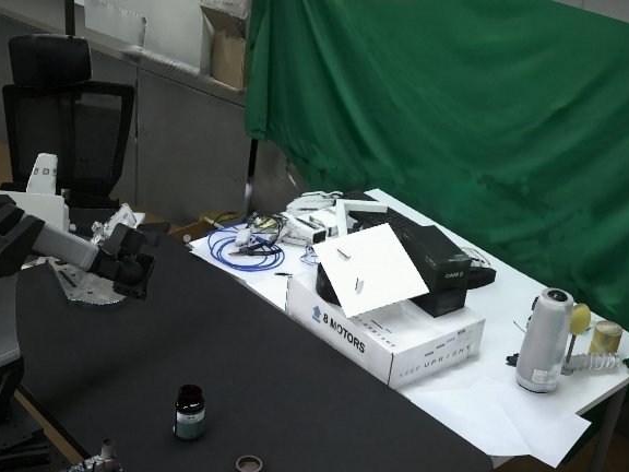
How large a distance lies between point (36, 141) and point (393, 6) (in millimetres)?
1333

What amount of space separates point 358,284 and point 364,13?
4.031 feet

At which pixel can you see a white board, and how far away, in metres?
(360, 261), 2.427 metres

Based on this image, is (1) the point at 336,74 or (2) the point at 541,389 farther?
(1) the point at 336,74

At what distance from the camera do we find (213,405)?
2128 millimetres

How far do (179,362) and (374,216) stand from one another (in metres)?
1.04

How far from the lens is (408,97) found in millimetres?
3148

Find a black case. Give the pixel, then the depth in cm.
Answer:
(443, 298), 238.0 cm

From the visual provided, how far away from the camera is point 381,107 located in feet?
10.72

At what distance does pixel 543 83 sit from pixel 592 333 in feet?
2.46

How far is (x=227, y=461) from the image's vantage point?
1.97 m

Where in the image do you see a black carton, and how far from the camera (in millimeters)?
[430,251], 2387 millimeters

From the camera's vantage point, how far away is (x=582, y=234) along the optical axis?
2.78 meters

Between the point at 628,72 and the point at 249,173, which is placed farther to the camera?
the point at 249,173

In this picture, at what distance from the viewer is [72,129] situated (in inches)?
131.03

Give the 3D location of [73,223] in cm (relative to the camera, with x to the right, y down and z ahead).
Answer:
(-85.3, -4.5, 334.2)

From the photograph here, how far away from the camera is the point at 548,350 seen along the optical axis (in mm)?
2274

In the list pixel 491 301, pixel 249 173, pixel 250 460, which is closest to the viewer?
pixel 250 460

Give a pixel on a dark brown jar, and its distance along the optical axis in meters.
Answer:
(186, 429), 1.991 meters

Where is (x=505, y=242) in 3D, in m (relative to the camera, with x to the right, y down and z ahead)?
(0.618, 0.020, 3.010)

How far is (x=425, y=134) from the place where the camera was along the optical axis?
123.94 inches
